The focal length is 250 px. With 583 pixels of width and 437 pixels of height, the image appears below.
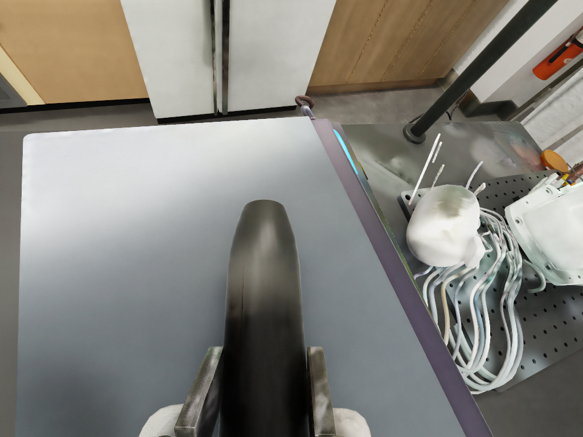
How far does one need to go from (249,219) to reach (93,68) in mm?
1478

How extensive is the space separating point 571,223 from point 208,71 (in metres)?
1.34

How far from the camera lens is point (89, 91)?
119.9 centimetres

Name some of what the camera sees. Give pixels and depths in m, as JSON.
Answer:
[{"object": "round orange lid", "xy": [559, 162], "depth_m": 0.603}, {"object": "black cylinder", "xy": [257, 312], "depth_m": 0.109}, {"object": "tall wooden cabinet", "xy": [394, 12], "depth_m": 1.405}]

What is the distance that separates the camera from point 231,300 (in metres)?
0.12

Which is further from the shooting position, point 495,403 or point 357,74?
point 357,74

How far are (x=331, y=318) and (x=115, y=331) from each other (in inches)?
5.40

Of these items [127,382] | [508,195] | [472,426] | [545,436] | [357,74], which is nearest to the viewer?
[127,382]

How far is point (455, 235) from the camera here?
1.001 ft

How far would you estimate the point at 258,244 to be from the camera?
0.12 m

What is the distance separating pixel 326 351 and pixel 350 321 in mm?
29

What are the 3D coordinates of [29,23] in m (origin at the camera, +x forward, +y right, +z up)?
(0.915, -0.963, 0.718)

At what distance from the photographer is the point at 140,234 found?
0.17 metres

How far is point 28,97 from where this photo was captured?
3.708ft

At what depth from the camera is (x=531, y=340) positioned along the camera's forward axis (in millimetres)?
367

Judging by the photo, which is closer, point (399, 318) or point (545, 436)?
point (399, 318)

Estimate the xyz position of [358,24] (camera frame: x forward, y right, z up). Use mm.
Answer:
(1393, 377, 1085)

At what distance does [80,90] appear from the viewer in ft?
3.87
